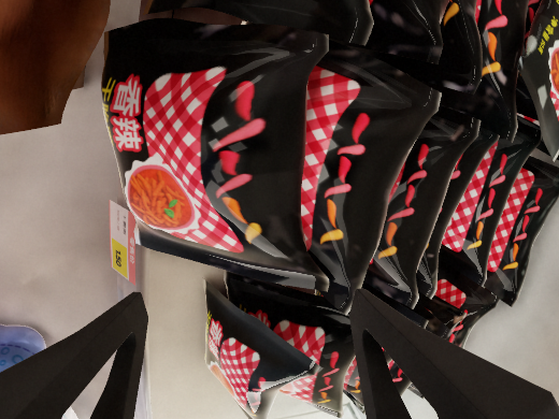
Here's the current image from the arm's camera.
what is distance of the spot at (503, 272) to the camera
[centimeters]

24.5 cm from the camera.

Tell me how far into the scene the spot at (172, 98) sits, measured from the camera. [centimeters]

Close to 13.8 cm.

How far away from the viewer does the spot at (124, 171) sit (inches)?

Roughly 6.8 in from the viewpoint.

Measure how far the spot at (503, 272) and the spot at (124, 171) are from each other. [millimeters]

Approximately 329 mm.

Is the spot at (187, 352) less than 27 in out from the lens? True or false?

True

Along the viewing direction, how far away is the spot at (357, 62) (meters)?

The camera is 0.160 m from the spot at (357, 62).

